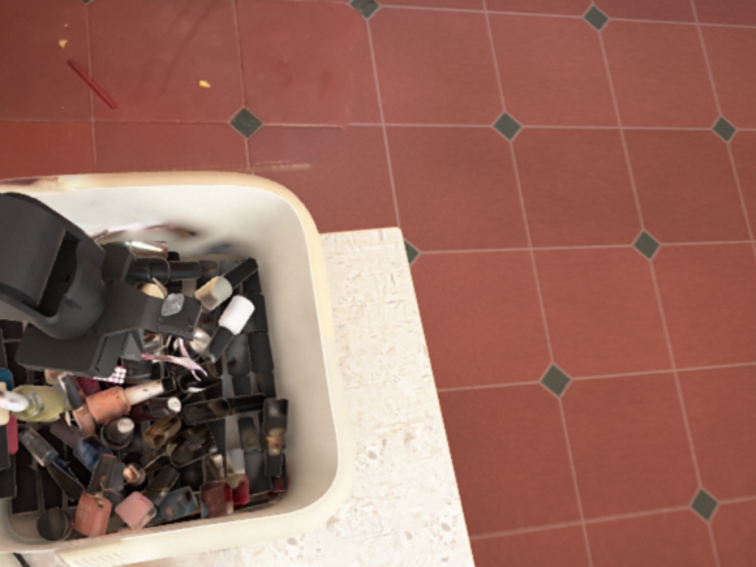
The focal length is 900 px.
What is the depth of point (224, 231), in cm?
90.8
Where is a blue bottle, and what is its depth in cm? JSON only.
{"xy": [90, 445], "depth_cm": 81.9}
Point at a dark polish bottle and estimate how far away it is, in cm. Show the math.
Position in the image: (256, 473)
Opposite edges: (244, 417), (261, 493)
Apparent span = √((261 − 244)² + (493 − 417)²) = 78 px
True span ≈ 7.7 cm
Depth = focal length × true span ÷ apparent span = 900 × 7.7 ÷ 78 = 88.8 cm
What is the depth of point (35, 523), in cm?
82.3
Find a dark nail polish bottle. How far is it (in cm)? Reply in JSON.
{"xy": [215, 412], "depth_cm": 85.5}
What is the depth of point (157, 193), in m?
0.817
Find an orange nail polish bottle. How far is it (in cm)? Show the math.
Position in the image: (115, 399)
Opposite edges: (89, 411), (173, 379)
Apparent span = √((173 − 89)² + (411 − 379)²) = 90 px
True span ≈ 8.0 cm
Depth = focal length × true span ÷ apparent span = 900 × 8.0 ÷ 90 = 80.0 cm
